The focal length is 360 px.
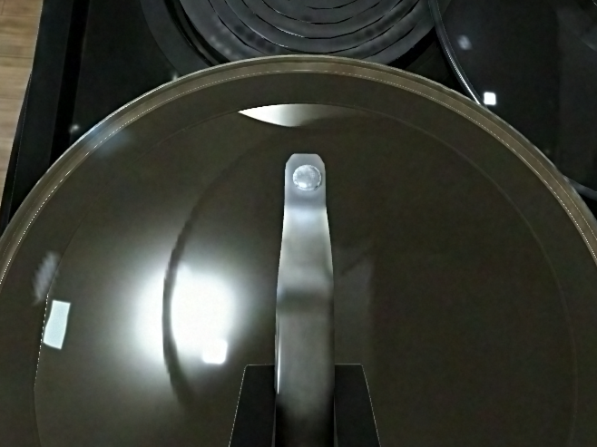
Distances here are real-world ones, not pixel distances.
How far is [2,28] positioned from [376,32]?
162.3 cm

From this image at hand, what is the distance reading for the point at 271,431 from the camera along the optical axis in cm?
6.2

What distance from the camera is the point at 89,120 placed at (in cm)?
23.6

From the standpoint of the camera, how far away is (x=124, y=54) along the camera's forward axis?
0.241m

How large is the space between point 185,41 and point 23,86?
54.97 inches

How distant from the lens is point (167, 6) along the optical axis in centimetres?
23.9

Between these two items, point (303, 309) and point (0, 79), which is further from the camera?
point (0, 79)

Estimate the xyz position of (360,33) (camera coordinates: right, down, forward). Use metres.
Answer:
(0.039, -0.119, 0.228)

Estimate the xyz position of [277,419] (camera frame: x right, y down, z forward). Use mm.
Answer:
(-4, 39, 70)

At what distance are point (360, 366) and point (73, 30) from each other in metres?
0.272

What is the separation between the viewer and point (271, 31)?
0.229m

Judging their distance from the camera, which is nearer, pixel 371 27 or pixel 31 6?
pixel 371 27

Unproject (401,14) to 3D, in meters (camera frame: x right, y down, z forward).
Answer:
(0.065, -0.131, 0.229)

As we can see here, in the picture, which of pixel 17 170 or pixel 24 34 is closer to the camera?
pixel 17 170

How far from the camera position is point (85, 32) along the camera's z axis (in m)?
0.244

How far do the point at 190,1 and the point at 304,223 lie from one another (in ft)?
0.677

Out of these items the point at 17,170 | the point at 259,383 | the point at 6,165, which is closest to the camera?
the point at 259,383

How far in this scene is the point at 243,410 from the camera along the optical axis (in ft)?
0.218

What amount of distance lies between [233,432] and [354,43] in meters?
0.226

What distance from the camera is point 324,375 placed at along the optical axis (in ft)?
0.236

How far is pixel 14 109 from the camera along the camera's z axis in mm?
1251

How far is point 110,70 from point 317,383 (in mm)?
249

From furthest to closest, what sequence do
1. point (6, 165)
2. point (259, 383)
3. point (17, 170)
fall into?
point (6, 165) > point (17, 170) > point (259, 383)
